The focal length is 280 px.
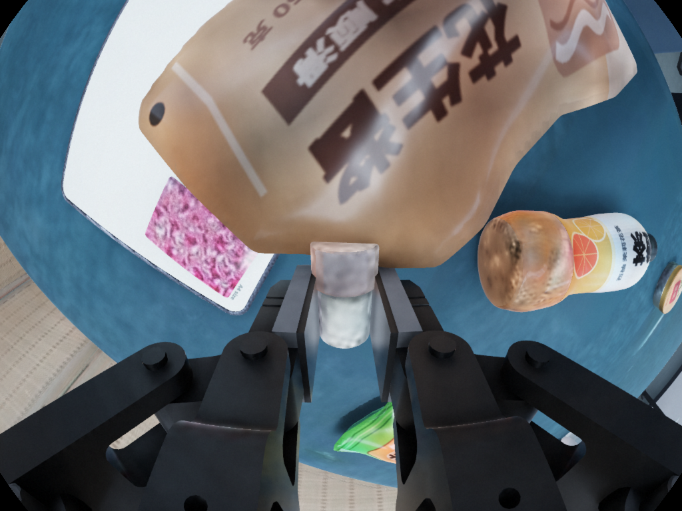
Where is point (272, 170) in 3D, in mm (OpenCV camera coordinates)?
(-18, -22, 68)

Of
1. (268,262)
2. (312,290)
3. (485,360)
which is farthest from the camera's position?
(268,262)

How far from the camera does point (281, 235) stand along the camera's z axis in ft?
0.253

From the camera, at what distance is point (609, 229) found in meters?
0.134

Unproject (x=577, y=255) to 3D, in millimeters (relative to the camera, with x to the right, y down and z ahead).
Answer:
(145, 0, 127)

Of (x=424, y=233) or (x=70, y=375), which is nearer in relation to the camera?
(x=424, y=233)

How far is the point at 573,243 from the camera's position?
128 mm

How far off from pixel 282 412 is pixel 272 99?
2.63 inches

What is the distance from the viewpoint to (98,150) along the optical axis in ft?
0.498

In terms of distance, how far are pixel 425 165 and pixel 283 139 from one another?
36 mm

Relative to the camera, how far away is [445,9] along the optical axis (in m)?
0.043

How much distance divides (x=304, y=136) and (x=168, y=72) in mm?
53

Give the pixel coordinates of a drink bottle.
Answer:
(541, 253)

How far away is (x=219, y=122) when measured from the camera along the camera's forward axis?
0.213ft

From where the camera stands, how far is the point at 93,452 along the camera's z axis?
0.023 metres

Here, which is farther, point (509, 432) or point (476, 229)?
point (476, 229)

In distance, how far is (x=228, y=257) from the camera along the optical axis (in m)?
0.186

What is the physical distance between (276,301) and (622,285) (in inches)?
9.70
